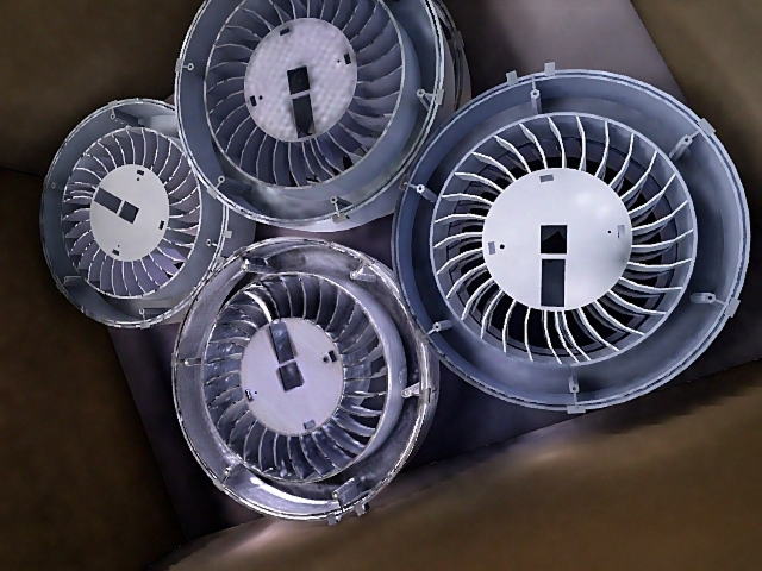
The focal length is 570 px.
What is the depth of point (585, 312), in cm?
34.5
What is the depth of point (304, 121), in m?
0.357
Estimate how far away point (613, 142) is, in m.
0.286
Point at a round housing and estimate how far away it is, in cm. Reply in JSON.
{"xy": [241, 56], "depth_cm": 34.0}
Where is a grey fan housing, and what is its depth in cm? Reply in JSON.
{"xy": [231, 441], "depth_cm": 33.8}
